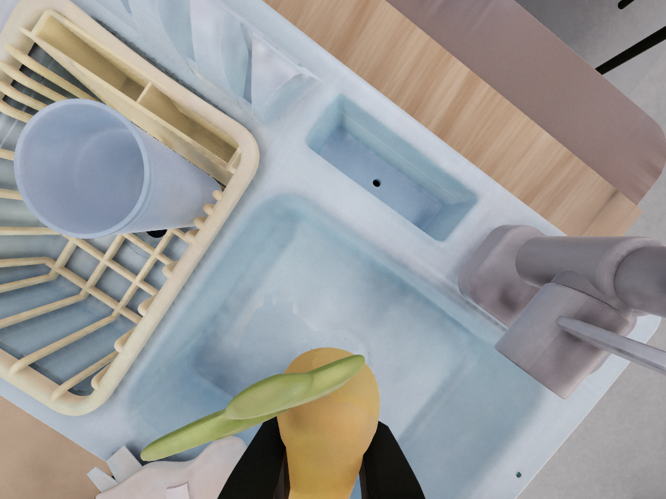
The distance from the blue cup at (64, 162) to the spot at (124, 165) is 0.9 in.
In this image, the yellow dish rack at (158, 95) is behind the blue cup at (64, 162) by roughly 1.0 in.
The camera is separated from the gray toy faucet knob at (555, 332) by 3.2 in.
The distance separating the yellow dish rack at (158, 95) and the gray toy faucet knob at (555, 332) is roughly 8.0 in.
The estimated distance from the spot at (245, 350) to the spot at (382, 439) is 5.2 in.
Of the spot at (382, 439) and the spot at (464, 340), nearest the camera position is the spot at (382, 439).
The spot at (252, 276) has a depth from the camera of 7.2 in.
